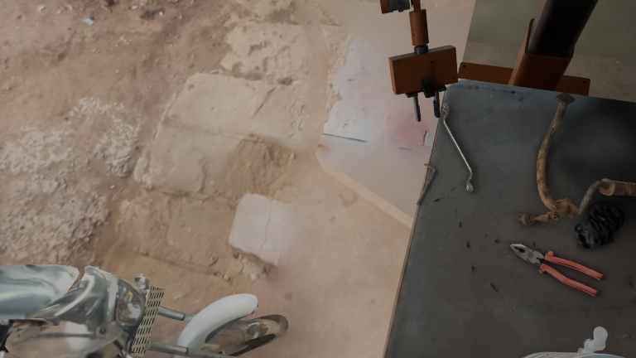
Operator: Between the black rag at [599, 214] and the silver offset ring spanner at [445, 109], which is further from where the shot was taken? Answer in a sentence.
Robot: Between the silver offset ring spanner at [445, 109] and the black rag at [599, 214], the object deeper in the scene is the silver offset ring spanner.
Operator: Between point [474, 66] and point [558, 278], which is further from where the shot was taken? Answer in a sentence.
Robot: Between point [558, 278] and point [474, 66], the object deeper in the scene is point [474, 66].
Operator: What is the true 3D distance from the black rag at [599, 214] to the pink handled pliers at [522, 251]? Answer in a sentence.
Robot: From the black rag at [599, 214] to the pink handled pliers at [522, 251] it is 0.202m.
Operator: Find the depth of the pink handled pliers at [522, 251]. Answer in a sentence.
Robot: Measured from the camera, the pink handled pliers at [522, 251] are 1.172m away.
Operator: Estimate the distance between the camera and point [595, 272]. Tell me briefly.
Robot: The range from the camera to point [595, 272] is 1.123m.
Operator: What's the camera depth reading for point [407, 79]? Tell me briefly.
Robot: In camera coordinates, point [407, 79] has a depth of 1.170m.
